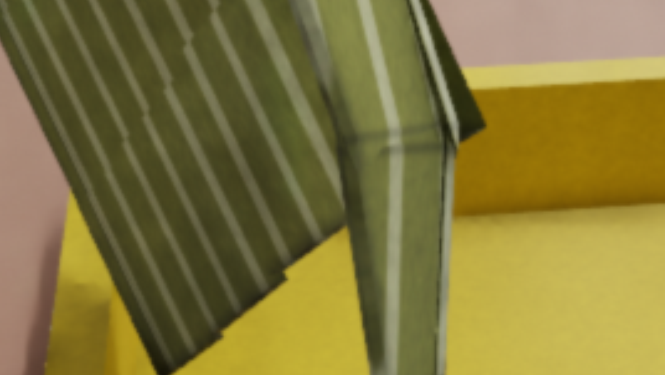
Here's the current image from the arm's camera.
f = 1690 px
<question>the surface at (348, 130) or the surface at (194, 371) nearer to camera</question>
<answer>the surface at (348, 130)</answer>
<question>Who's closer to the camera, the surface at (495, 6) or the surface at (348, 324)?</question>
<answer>the surface at (348, 324)</answer>
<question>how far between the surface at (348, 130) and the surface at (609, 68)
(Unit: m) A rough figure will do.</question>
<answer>approximately 0.50 metres</answer>
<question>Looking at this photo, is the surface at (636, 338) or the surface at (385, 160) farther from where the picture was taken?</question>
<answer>the surface at (636, 338)</answer>
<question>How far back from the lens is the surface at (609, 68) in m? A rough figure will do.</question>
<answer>approximately 0.81 metres</answer>
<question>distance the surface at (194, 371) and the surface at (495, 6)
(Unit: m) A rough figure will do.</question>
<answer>approximately 0.39 metres</answer>
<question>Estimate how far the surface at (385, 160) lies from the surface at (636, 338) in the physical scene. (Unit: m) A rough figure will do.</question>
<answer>approximately 0.43 metres</answer>
